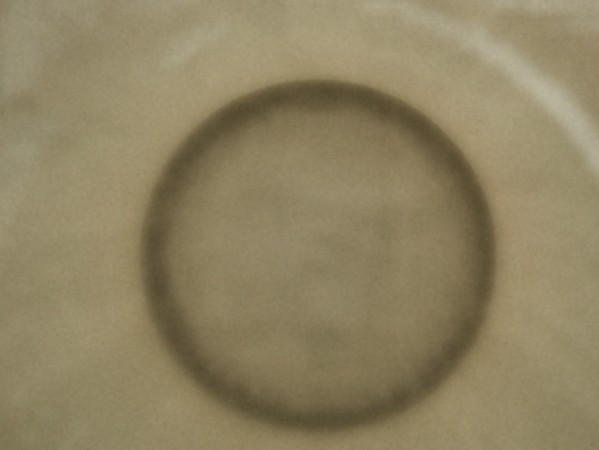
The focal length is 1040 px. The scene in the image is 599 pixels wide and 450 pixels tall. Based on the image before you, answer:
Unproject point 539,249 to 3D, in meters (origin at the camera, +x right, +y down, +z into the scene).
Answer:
(0.031, 0.003, 0.134)

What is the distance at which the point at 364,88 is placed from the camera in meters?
0.154

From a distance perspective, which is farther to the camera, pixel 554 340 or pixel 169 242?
pixel 169 242

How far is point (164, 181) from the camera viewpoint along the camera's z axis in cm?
15.7

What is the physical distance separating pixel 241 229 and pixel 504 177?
1.66 inches

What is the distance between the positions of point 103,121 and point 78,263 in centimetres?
2.2

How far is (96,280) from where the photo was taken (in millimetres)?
140

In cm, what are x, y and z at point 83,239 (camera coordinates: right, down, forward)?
(-2.8, 0.2, 13.4)

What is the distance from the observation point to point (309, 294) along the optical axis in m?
0.160

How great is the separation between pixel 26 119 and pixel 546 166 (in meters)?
0.058

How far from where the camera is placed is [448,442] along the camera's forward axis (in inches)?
5.50

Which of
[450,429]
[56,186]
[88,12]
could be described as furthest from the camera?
[450,429]

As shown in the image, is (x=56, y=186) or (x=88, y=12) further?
(x=56, y=186)

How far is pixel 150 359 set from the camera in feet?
0.495

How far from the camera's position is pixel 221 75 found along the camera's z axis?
137 mm

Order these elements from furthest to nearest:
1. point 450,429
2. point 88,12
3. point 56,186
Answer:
point 450,429 > point 56,186 > point 88,12

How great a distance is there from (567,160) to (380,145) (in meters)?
0.049

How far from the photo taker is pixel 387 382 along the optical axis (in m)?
0.160

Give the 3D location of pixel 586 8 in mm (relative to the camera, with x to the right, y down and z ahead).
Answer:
(21, -16, 78)

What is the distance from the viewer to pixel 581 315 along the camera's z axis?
11.9 cm

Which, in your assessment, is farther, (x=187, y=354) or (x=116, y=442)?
(x=187, y=354)
